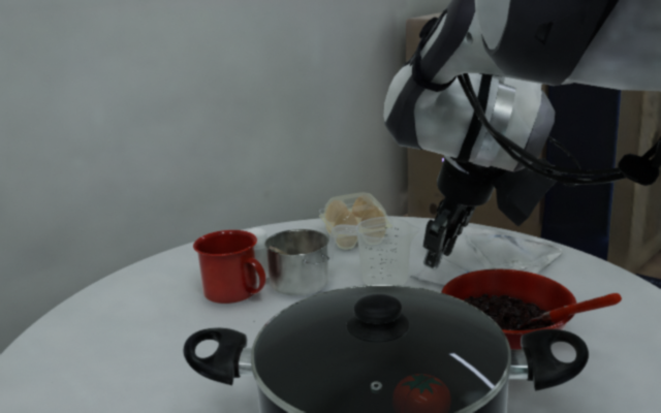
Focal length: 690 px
| viewer distance to the black pot near column 536, row 355 | 25.2 in |
| the red mug near column 238, row 272 distance from lens | 38.1 in |
| spatial distance the red mug near column 238, row 272 to the red-handled spoon near column 579, row 308 | 17.9 in |
